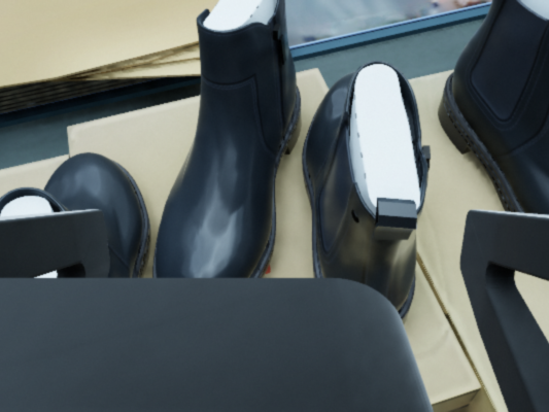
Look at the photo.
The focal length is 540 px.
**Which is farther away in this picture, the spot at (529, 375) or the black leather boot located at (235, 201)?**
The black leather boot located at (235, 201).

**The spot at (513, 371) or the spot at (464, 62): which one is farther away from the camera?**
The spot at (464, 62).

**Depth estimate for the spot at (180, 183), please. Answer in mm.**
Around 419 mm.

